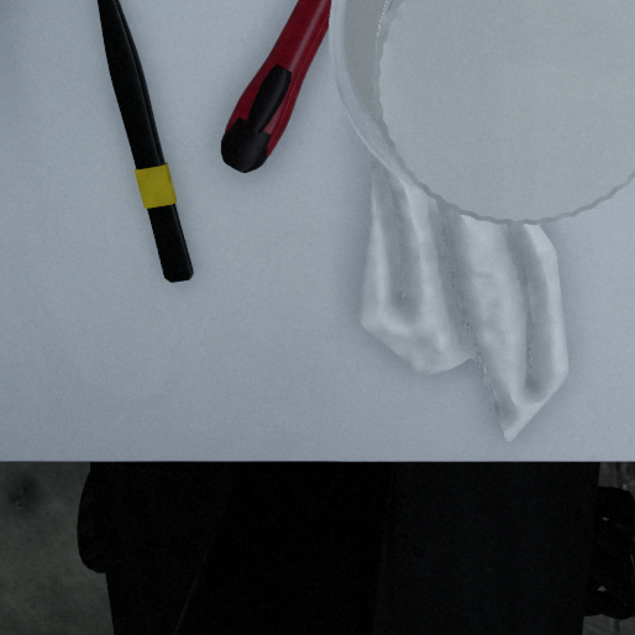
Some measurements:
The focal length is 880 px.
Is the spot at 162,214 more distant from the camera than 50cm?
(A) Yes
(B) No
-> (B) No
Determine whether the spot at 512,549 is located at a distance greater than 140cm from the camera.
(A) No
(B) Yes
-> (A) No
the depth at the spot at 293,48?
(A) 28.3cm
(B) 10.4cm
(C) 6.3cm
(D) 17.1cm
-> (A) 28.3cm
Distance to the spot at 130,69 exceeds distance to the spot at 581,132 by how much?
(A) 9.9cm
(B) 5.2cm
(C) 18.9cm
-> (C) 18.9cm
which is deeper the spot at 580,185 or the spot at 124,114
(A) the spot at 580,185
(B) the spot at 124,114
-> (B) the spot at 124,114
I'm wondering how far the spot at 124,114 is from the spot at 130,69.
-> 1.6cm
